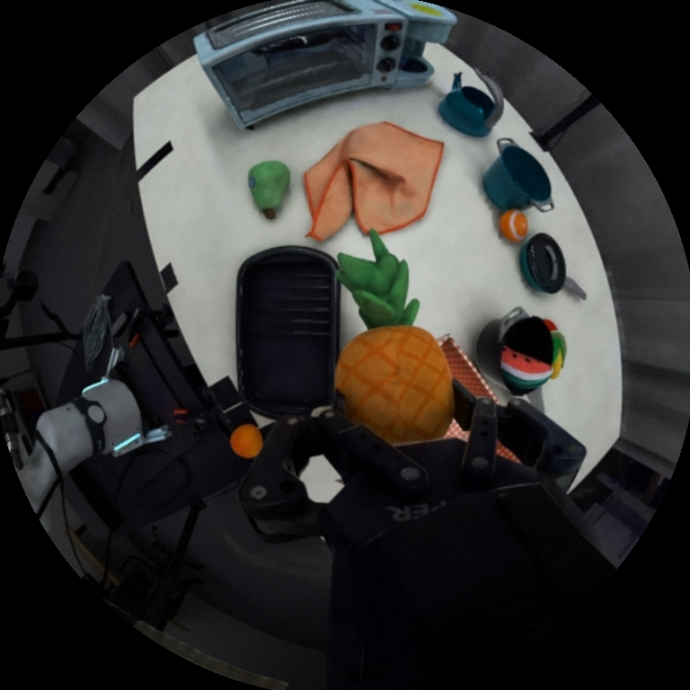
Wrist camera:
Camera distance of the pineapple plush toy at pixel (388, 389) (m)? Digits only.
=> 0.130
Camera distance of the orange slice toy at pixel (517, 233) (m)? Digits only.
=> 0.306
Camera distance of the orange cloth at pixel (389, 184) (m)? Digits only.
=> 0.318
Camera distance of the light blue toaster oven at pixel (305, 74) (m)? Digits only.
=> 0.212
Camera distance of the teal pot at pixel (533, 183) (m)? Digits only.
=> 0.288
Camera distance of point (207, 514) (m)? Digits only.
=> 1.297
